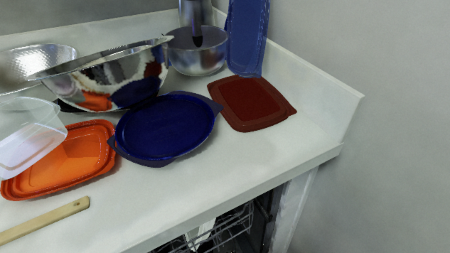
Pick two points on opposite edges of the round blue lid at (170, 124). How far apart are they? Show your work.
Physical size ~ 19.0 cm
Edge pixels: (117, 143), (212, 111)
Size in pixels = sqrt((212 - 117)**2 + (143 - 111)**2) = 100 px
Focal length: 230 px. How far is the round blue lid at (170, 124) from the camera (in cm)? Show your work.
Distance = focal length * physical size / size in pixels = 230 * 19.0 / 100 = 43.7 cm
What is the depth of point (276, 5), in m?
0.49
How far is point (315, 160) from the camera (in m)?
0.43
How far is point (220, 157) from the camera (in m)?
0.42
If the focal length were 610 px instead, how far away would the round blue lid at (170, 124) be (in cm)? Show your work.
Distance = focal length * physical size / size in pixels = 610 * 19.0 / 100 = 115.9 cm
